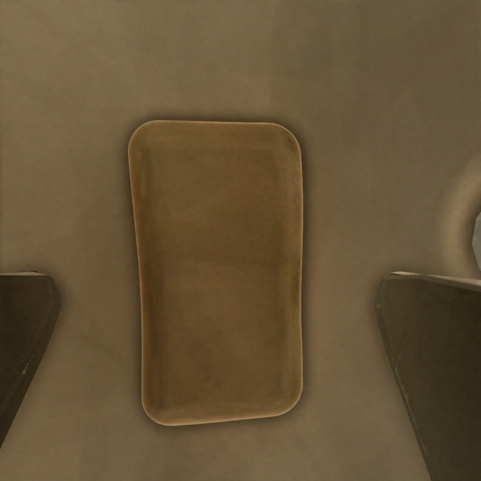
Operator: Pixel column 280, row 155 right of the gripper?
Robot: yes
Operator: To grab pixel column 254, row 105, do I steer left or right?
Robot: right
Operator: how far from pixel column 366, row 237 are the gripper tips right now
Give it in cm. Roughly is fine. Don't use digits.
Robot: six centimetres
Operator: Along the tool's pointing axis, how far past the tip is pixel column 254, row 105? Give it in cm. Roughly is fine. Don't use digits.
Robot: five centimetres
